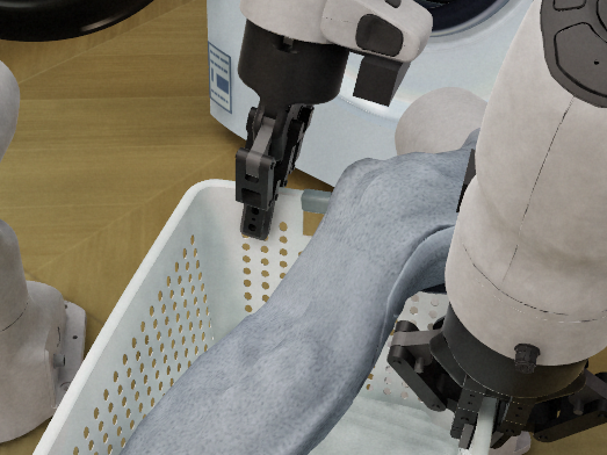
1. Check whether the distance from the camera to the white plastic basket at (212, 242) exceeds 1000 millimeters.
no
2. How far is pixel (394, 262) from me, looking through this camera (millimeters)? Leave out the unit.
610
3. i need the depth for pixel (398, 103)
Answer in millimeters. Leave out the unit.
1264
